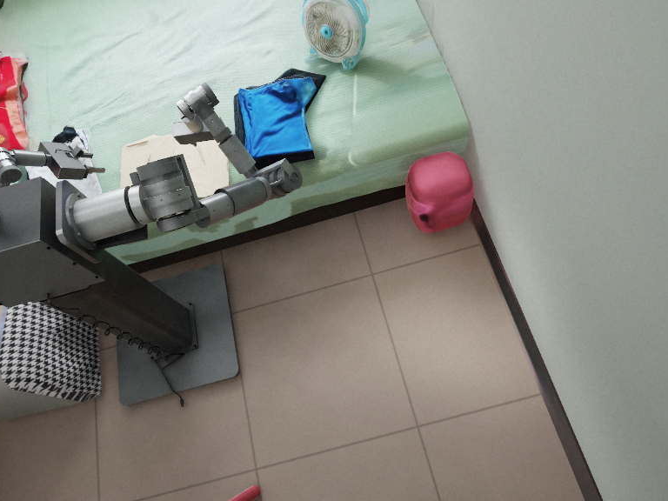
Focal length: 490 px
Measured point to point, the folded blue shirt at <263, 124> and the pink rounded block at <430, 183> are two feet apart.
The distance from the camera to the pink rounded block at <430, 183> is six feet.
The point at <20, 114> appears at a camera distance of six feet.
The point at <337, 205> and the point at <27, 305> sit about four feet from each other.
Between the point at <59, 286> and the point at <337, 25>, the distance is four feet.
The 3D distance between the point at <163, 168> and the point at <20, 114> comes to four feet.
By my estimate, the folded blue shirt at <263, 124> is six feet from the camera.
The camera is separated from the point at <163, 168> by four feet.
